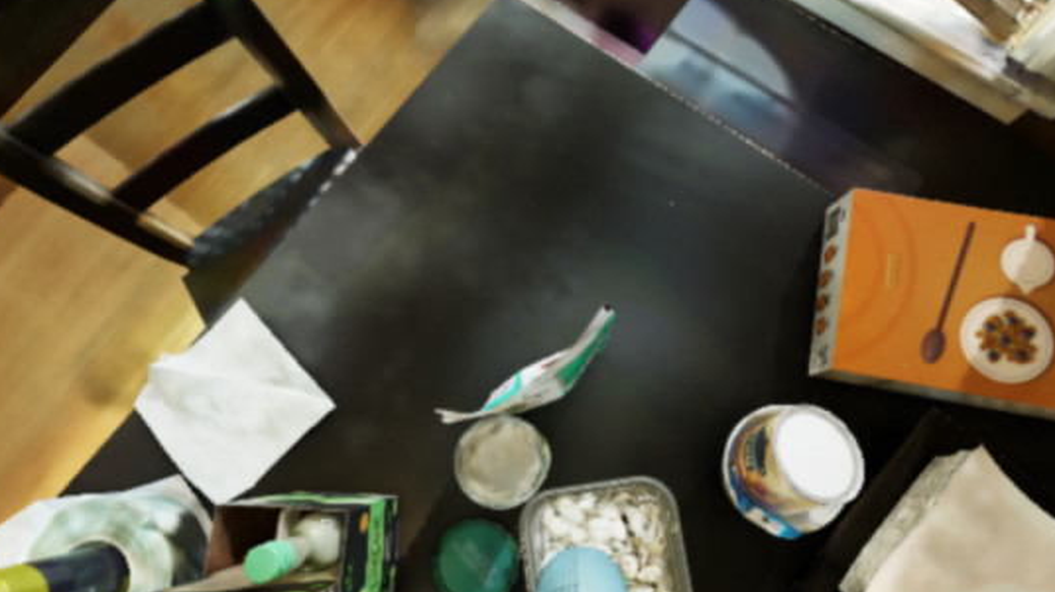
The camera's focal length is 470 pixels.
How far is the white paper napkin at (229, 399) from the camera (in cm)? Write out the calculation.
True size: about 16.2 cm
Opposite edges: (168, 454), (286, 350)
Apparent size = sqrt((286 - 168)^2 + (454 - 350)^2) = 157 px
Depth = focal length * true size / apparent size = 470 * 16.2 / 157 = 48.5 cm
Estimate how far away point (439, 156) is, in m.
0.55
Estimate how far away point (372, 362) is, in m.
0.52
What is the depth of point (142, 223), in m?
0.76
